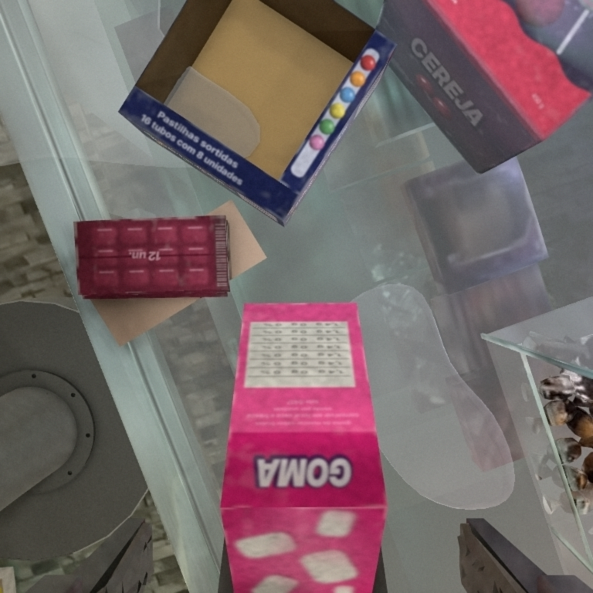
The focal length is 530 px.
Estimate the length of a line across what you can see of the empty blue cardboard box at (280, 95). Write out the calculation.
Physical span ≈ 12.2 cm
Opposite edges: (172, 24), (343, 136)
Apparent span = √((343 − 172)² + (136 − 24)²) = 204 px
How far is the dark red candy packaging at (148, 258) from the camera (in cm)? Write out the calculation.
Physical span ≈ 10.2 cm
Opposite edges: (75, 261), (228, 255)
Apparent span = √((228 − 75)² + (261 − 255)²) = 153 px
Depth = focal length × physical span ÷ apparent span = 530 × 10.2 ÷ 153 = 35.3 cm
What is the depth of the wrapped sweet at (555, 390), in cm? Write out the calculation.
Physical span ≈ 1.6 cm
Opposite edges: (554, 376), (557, 399)
Apparent span = √((557 − 554)² + (399 − 376)²) = 23 px
Depth = focal length × physical span ÷ apparent span = 530 × 1.6 ÷ 23 = 36.9 cm
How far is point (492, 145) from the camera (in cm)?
32.0
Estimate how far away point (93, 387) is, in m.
1.075
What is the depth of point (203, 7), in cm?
33.2
